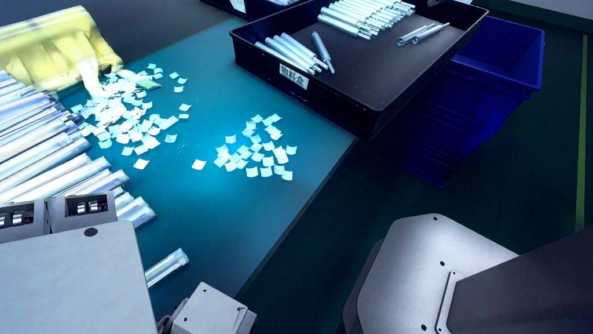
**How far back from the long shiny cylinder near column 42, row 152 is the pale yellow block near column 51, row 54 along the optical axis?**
3 inches.

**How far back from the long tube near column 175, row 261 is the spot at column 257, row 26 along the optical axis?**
9 inches.

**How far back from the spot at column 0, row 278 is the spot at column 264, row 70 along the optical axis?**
13 inches.

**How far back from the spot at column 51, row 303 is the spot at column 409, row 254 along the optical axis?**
24 inches.

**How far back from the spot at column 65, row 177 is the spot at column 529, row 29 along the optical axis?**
35 inches.

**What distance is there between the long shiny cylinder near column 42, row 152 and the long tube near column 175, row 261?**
9 inches.

